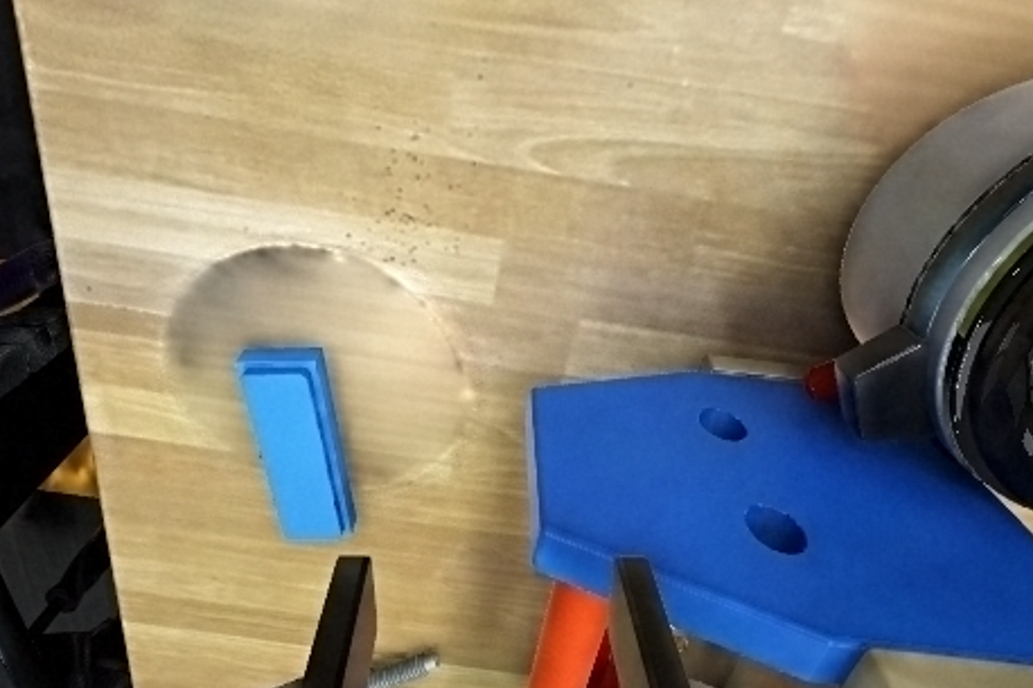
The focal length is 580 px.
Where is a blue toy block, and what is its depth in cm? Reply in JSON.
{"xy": [303, 407], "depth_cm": 22.4}
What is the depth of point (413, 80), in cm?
18.3
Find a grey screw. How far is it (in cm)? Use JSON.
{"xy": [377, 677], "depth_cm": 30.9}
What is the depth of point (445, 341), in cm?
22.5
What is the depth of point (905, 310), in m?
0.162
